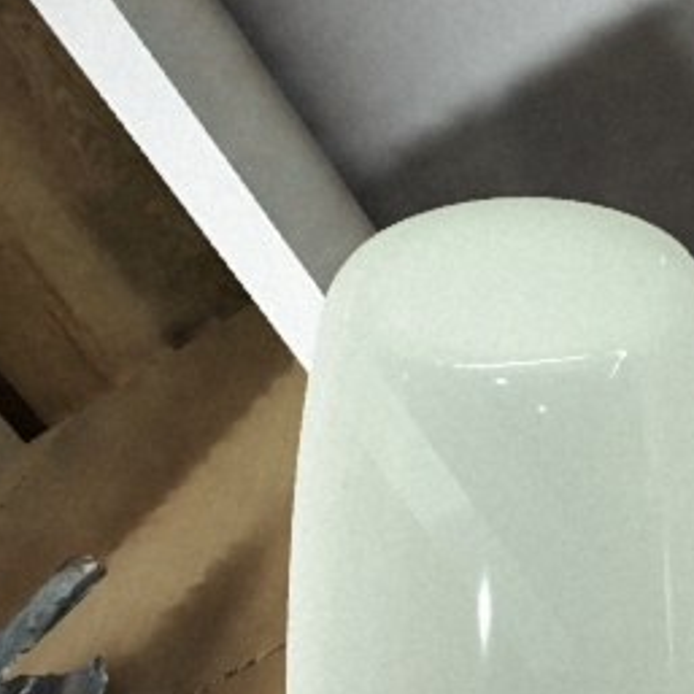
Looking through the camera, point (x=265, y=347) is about 76 cm away.
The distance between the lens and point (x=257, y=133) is 22 cm.
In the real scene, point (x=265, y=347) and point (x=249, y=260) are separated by 57 cm, point to point.
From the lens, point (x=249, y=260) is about 20 cm away.
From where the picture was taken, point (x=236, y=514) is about 51 cm away.
